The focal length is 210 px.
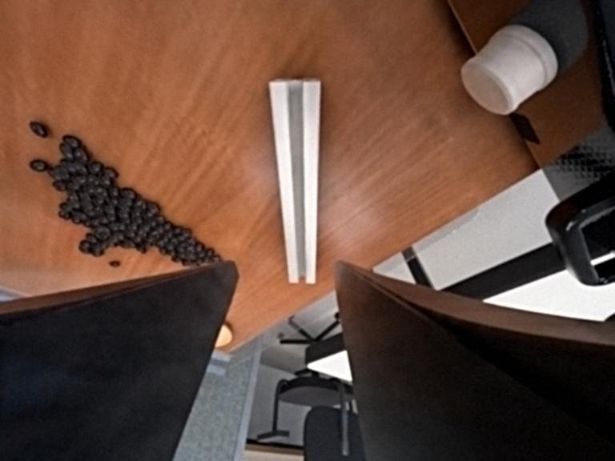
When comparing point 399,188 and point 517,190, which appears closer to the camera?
point 399,188

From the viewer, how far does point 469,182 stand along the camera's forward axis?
13.4 centimetres

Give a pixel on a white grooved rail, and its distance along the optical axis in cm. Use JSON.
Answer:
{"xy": [297, 211], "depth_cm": 12.9}

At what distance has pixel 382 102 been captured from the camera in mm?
106

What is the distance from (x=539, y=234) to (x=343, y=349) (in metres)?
1.409

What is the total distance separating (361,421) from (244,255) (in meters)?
0.145

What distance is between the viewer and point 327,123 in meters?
0.113

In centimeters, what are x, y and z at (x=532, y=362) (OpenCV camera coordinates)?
(1.6, 0.9, 1.5)

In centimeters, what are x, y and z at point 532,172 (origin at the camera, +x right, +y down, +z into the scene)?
(14.0, -3.6, 12.9)

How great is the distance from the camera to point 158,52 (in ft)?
0.313

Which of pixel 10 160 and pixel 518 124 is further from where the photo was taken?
pixel 10 160

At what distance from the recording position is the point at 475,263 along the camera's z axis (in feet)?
4.047

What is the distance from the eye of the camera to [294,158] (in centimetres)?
10.8

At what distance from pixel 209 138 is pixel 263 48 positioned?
0.053 metres

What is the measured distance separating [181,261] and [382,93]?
7.58 inches

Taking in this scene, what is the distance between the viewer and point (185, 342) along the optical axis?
58 millimetres

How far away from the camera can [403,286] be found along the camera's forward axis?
42mm

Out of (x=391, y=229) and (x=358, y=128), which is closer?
(x=358, y=128)
